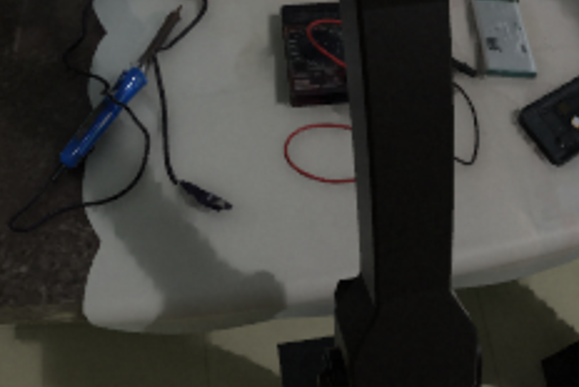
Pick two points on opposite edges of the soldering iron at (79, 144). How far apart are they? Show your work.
True size ≈ 9.9 cm
Endpoints: (50, 182), (114, 102)
Size in pixels = √((114 − 50)² + (182 − 102)²) = 102 px
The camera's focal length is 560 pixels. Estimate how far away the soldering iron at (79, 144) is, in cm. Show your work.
Distance from the camera = focal length × true size / size in pixels = 560 × 9.9 / 102 = 54.4 cm
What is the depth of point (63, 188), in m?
0.511
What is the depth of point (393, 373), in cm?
25.2
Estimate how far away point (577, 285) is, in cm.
109.6
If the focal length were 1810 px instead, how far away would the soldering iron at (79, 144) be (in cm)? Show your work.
Distance from the camera = focal length × true size / size in pixels = 1810 × 9.9 / 102 = 175.7 cm
